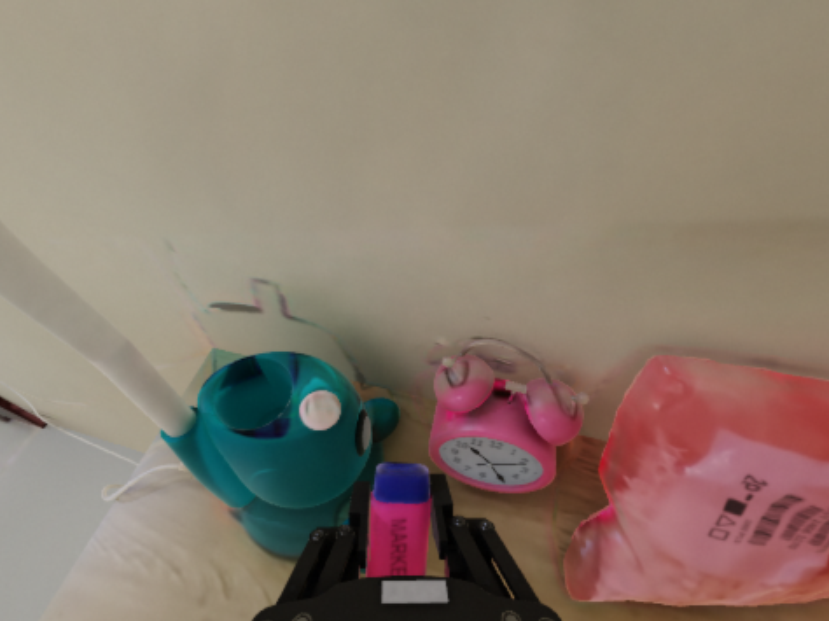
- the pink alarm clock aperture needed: 3.4 inches
